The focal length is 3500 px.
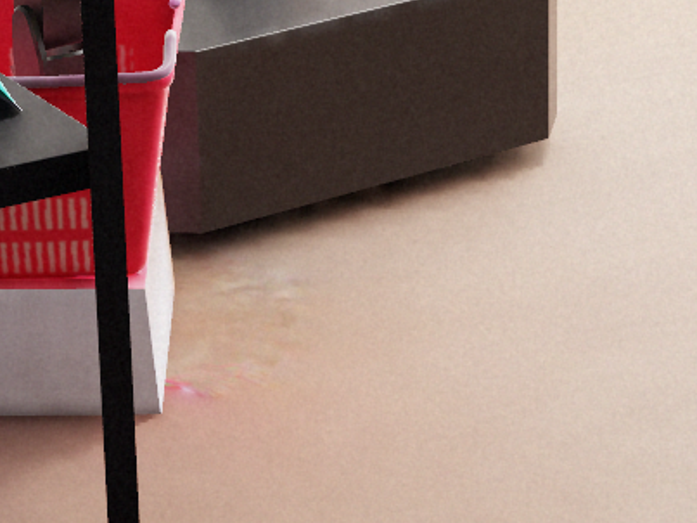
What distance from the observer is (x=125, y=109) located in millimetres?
3342

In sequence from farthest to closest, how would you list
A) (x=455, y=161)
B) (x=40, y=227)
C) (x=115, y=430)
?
(x=455, y=161)
(x=40, y=227)
(x=115, y=430)

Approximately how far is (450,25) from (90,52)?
1157 millimetres

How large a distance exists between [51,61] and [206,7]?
518 mm

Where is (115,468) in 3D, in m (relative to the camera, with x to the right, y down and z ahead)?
(-0.198, 0.176, 2.977)

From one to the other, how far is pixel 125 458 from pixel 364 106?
100.6 cm

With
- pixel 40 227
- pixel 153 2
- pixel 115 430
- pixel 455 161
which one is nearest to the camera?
pixel 115 430

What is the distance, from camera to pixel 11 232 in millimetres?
3407

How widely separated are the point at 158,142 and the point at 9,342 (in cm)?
24.8

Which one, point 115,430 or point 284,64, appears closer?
point 115,430

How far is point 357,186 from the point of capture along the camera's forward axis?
12.901ft

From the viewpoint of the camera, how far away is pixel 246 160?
150.76 inches

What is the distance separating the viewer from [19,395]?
11.324ft

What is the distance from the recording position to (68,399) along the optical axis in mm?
3453

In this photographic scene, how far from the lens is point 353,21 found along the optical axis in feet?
12.662

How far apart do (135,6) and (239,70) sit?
187mm

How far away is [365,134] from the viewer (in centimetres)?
391.7

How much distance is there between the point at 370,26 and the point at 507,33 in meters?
0.197

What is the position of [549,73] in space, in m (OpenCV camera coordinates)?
(0.232, -0.217, 4.052)

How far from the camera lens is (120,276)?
2.918 meters

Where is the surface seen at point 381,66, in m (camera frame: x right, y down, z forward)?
(0.037, -0.217, 3.901)

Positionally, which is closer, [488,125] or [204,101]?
[204,101]

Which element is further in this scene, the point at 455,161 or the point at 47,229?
the point at 455,161
